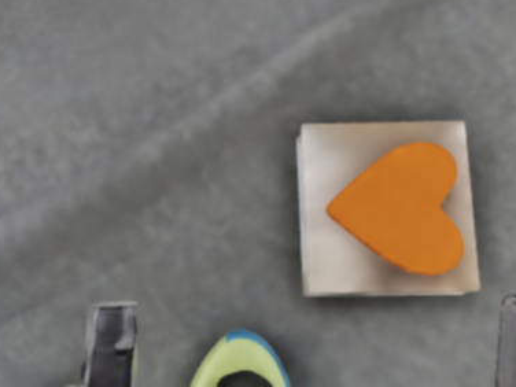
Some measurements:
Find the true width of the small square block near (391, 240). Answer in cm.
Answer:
5.0cm wide.
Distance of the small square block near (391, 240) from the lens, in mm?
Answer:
241mm.
